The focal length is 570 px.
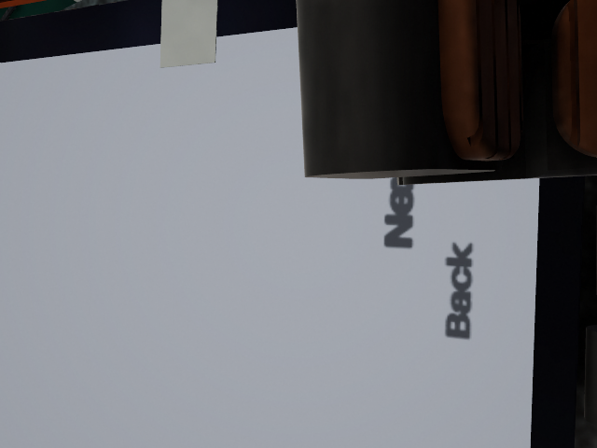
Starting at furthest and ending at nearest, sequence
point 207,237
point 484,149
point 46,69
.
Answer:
point 46,69 → point 207,237 → point 484,149

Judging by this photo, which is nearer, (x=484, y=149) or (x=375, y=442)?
(x=484, y=149)

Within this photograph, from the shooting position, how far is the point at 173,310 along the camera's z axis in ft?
0.537

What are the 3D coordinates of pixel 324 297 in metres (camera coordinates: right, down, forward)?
(0.006, 0.018, 0.144)

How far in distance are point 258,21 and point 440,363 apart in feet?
0.313

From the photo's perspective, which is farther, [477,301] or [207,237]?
[207,237]

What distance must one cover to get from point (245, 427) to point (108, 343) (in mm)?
51

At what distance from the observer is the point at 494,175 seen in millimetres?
64

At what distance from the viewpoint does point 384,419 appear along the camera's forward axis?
0.457 ft

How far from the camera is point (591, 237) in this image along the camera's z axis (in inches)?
5.30

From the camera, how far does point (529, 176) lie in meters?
0.063

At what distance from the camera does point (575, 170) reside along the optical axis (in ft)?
0.199

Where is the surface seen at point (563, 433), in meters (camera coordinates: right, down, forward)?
(0.057, 0.045, 0.123)

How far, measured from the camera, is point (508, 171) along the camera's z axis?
6.4 centimetres

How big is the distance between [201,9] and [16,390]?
0.455 ft

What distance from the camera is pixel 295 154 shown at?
14.5 cm

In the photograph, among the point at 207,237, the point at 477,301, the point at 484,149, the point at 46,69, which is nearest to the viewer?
the point at 484,149

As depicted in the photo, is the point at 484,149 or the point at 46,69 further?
the point at 46,69

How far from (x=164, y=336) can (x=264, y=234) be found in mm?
45

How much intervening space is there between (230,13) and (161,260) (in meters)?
0.070

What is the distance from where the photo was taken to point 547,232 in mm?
122

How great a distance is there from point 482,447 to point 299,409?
0.149 feet

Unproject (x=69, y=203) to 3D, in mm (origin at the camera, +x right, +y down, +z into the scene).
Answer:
(-71, -6, 178)
